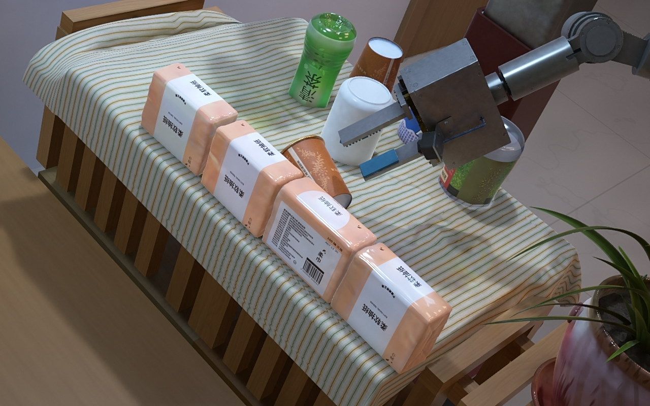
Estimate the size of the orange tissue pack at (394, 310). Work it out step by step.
Actual size ≈ 12.3 cm
Edges: (348, 268), (433, 347)
Size in the image = √((433 - 348)² + (347 - 268)²) = 116 px
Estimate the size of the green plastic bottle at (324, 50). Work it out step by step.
Actual size ≈ 13.3 cm
Edges: (303, 105), (339, 15)
Size in the image = √((339 - 303)² + (105 - 15)²) = 97 px
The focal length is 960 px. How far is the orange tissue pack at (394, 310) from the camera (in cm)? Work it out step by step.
Depth = focal length × actual size / size in the image = 960 × 12.3 / 116 = 101.8 cm
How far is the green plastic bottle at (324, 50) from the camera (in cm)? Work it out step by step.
Depth = focal length × actual size / size in the image = 960 × 13.3 / 97 = 131.6 cm
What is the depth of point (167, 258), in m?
1.461
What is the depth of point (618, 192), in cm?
291.4
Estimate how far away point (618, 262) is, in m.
1.005
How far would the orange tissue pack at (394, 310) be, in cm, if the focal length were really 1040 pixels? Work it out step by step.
Depth = focal length × actual size / size in the image = 1040 × 12.3 / 116 = 110.3 cm
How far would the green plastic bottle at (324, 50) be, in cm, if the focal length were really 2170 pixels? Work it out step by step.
Depth = focal length × actual size / size in the image = 2170 × 13.3 / 97 = 297.5 cm
